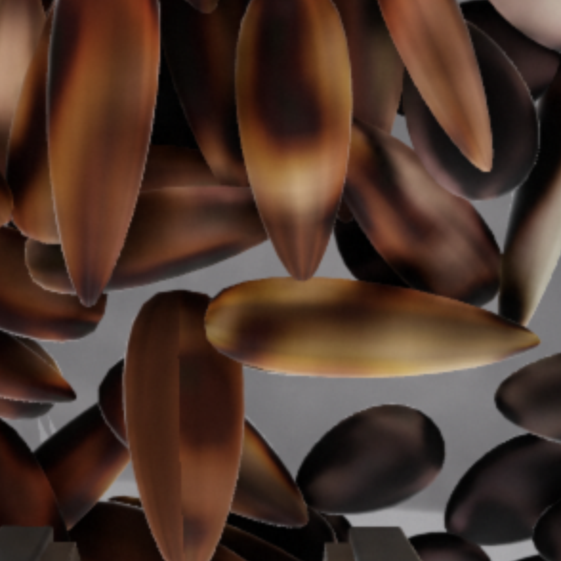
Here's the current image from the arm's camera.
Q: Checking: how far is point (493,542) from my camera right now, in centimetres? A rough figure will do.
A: Maybe 12 centimetres.
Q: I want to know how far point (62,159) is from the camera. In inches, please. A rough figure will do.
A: I'd say 3 inches.
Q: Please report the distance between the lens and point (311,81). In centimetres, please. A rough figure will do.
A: Roughly 9 centimetres from the viewpoint.
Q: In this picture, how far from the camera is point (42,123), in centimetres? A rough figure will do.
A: Looks like 9 centimetres.
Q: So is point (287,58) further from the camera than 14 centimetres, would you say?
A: no
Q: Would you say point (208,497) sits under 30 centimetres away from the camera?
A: yes
